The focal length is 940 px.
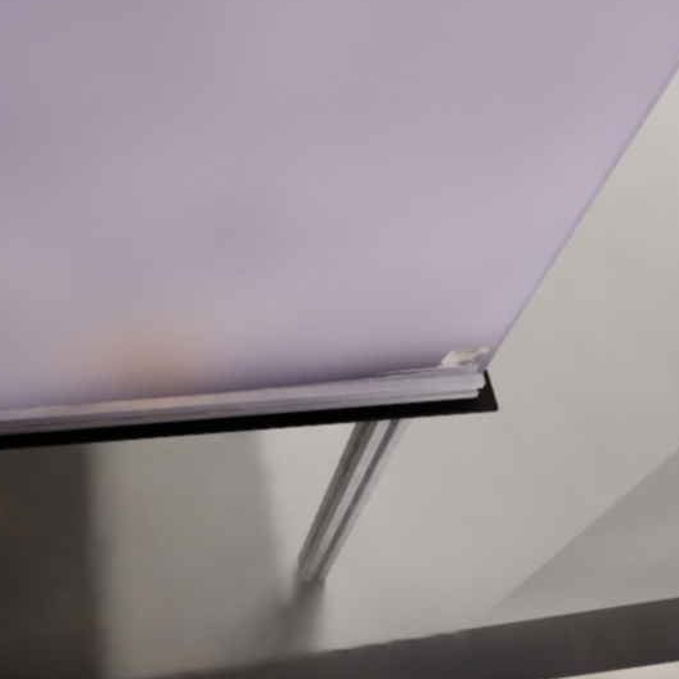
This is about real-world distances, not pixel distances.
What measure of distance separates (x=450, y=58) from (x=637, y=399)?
4.402ft

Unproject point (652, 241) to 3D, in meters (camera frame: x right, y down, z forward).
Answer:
(0.619, -0.195, 1.988)

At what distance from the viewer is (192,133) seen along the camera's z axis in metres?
0.546

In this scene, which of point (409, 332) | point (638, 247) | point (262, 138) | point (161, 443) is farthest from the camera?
point (638, 247)

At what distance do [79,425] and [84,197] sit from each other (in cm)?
30.7

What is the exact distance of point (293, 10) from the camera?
488 millimetres

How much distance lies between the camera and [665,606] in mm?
1574

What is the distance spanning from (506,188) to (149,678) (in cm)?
99.7

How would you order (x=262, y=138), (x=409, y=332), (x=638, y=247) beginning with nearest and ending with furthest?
(x=262, y=138)
(x=409, y=332)
(x=638, y=247)

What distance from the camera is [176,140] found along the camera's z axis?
1.799 feet

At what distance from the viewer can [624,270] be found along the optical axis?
1934 mm

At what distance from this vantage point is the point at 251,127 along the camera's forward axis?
0.555 meters

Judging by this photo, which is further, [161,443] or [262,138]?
[161,443]

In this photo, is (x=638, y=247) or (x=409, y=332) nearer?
(x=409, y=332)

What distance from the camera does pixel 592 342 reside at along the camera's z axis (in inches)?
71.95

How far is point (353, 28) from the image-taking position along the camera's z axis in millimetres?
510

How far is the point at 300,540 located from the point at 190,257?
0.943 metres

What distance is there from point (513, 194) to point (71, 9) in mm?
350

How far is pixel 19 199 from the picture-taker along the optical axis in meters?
0.559

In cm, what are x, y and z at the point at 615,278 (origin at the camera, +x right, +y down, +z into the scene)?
(52.9, -11.7, 192.0)

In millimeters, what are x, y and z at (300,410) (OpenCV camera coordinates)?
(-38, 67, 877)

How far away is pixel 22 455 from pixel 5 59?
3.761ft
